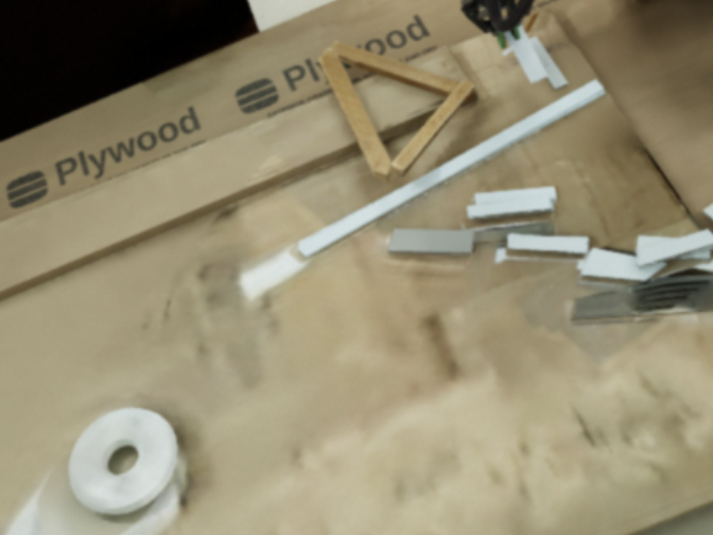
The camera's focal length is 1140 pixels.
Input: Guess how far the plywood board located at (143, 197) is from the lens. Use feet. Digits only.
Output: 6.5
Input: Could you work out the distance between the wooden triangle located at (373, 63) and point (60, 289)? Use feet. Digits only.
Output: 2.2
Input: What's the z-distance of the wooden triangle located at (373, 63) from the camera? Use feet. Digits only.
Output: 6.7
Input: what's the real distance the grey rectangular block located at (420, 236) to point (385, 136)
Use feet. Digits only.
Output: 0.8
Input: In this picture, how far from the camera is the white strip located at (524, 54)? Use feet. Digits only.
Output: 6.5
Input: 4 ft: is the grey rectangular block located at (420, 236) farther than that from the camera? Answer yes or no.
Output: Yes.
